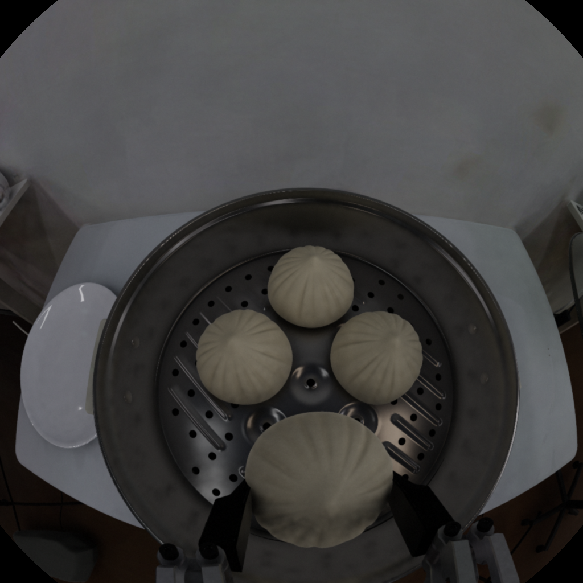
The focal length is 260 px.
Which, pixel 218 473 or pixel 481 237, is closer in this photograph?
pixel 218 473

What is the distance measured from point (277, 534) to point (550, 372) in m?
0.590

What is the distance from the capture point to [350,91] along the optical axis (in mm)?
302

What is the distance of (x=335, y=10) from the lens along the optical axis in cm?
18.8

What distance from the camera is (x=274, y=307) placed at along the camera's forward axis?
22.0 cm

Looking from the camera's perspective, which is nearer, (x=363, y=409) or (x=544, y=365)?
(x=363, y=409)

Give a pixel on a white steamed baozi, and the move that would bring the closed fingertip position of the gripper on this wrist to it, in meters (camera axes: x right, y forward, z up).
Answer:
[292, 294], offset (-0.014, 0.085, 0.096)

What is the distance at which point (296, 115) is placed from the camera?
0.345 meters

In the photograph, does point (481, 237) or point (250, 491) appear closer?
point (250, 491)

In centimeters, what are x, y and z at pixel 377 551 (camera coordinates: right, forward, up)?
(5.7, 10.1, -17.2)

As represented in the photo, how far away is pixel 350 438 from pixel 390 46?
0.445 meters

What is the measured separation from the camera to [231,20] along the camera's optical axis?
200 mm

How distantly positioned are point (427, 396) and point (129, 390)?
0.247 meters

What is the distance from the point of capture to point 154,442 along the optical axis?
0.163m

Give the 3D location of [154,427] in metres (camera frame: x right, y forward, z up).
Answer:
(-0.116, 0.175, -0.115)

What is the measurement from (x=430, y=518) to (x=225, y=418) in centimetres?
16.6

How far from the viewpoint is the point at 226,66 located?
264 millimetres

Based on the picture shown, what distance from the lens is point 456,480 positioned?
4.92 inches
